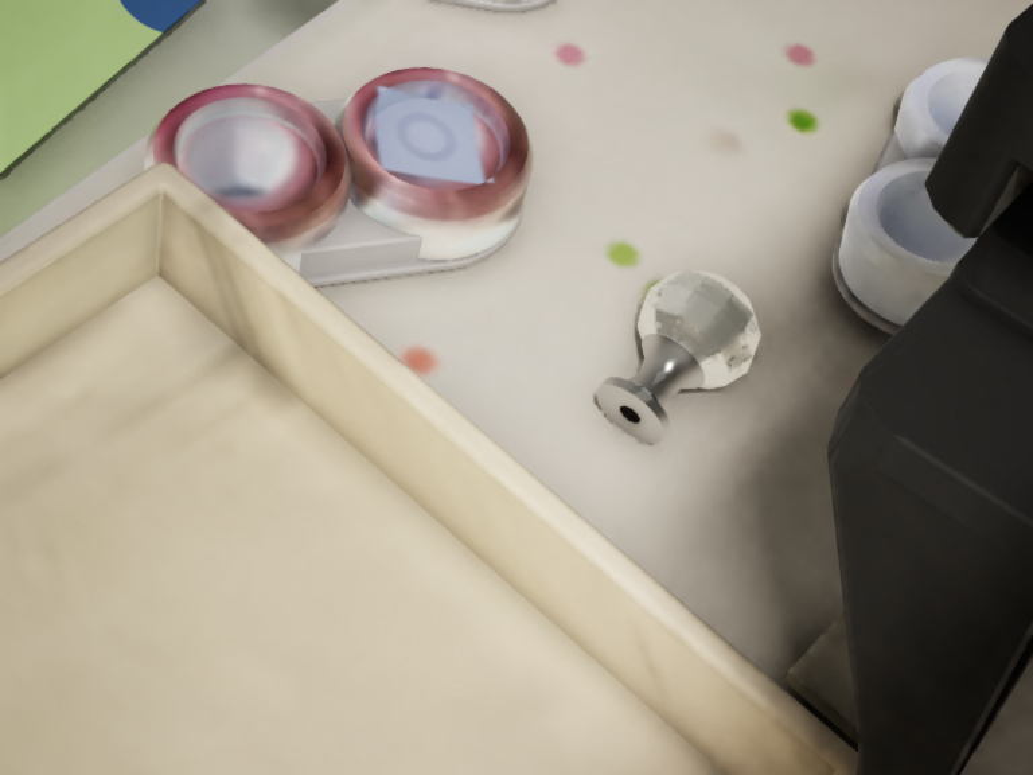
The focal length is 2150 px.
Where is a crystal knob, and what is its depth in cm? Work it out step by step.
Location: (683, 342)
Edge pixels: (641, 440), (724, 278)
Size in pixels = sqrt((724 - 641)^2 + (440 - 278)^2) = 182 px
Physical size: about 2.6 cm
Depth = focal length * physical size / size in pixels = 2150 * 2.6 / 182 = 30.7 cm
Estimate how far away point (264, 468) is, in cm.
29.6
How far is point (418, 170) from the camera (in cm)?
32.5
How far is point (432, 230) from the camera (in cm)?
32.0
